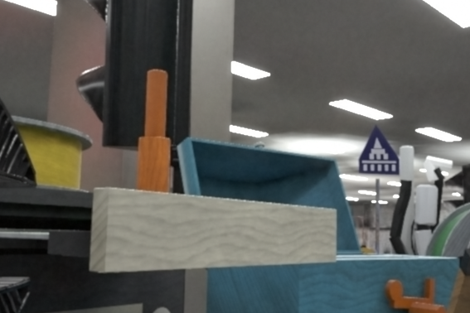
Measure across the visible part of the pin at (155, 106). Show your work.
True size ≈ 4.9 cm
Opposite edges: (154, 136), (157, 70)
Size in the image = sqrt((157 - 154)^2 + (136 - 70)^2) = 66 px
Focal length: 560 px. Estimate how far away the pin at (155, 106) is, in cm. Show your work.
Distance = focal length * true size / size in the image = 560 * 4.9 / 66 = 41.6 cm
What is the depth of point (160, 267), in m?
0.188
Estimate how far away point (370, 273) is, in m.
0.426
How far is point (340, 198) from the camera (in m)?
0.614
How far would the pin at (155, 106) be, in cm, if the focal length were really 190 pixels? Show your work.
Distance = focal length * true size / size in the image = 190 * 4.9 / 66 = 14.1 cm
